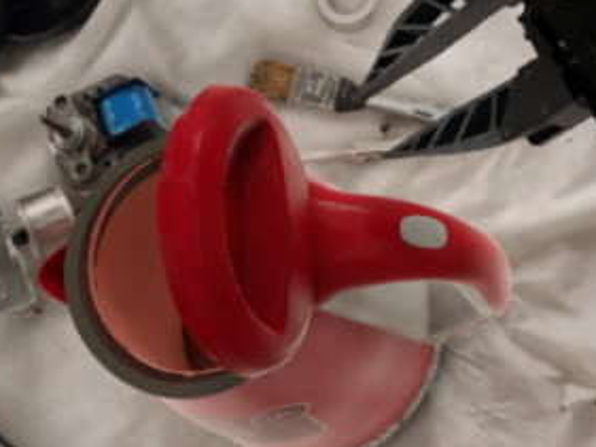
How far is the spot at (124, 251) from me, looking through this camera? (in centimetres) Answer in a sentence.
Along the camera's viewing axis, the spot at (124, 251) is 66.3 cm out.
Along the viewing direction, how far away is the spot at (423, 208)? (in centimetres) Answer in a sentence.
The spot at (423, 208) sits 58.1 cm from the camera.
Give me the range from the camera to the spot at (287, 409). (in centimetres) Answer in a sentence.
From the lens, the spot at (287, 409) is about 64.7 cm away.
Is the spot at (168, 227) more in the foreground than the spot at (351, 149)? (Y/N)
Y
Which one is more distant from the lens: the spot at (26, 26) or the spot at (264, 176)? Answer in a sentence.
Measured from the camera, the farther of the spot at (26, 26) and the spot at (264, 176) is the spot at (26, 26).
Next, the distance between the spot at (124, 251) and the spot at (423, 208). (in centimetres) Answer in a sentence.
Between the spot at (124, 251) and the spot at (423, 208), the distance is 16.8 cm.
